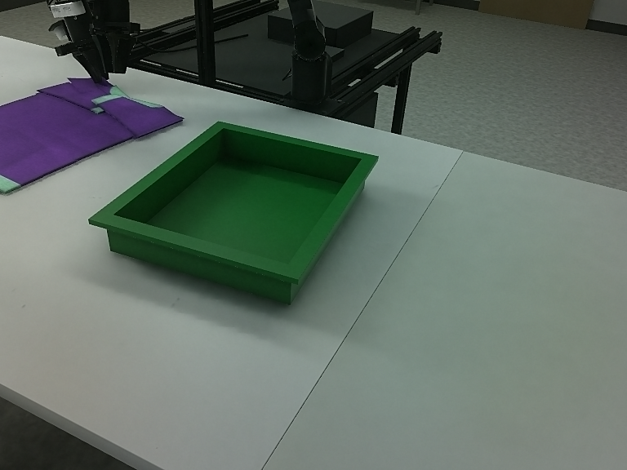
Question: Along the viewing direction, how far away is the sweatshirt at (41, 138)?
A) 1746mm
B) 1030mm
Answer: B)

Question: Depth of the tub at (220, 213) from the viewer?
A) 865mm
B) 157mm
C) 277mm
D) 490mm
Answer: A)

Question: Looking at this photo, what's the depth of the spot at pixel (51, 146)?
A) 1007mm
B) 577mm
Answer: A)

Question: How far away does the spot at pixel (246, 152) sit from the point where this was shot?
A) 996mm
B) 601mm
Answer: A)

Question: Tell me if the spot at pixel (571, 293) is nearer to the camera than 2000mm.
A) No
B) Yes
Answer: B)

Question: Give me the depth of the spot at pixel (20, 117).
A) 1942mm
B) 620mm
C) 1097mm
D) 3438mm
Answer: C)

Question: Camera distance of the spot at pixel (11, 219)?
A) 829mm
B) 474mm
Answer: A)

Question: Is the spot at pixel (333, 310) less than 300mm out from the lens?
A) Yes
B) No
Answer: B)

